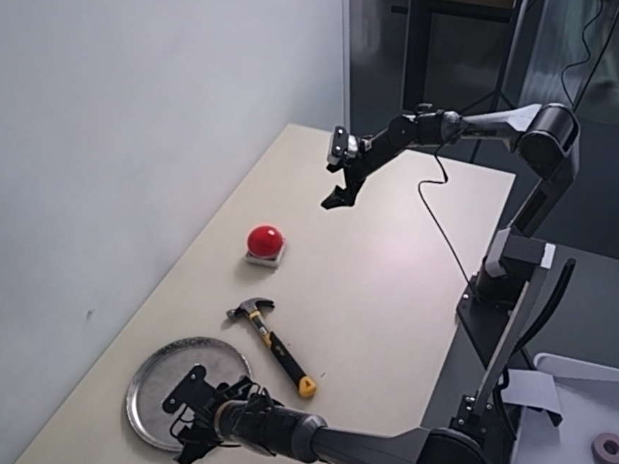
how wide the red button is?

0.10m

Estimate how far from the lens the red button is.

1.29m

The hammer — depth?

1.21m

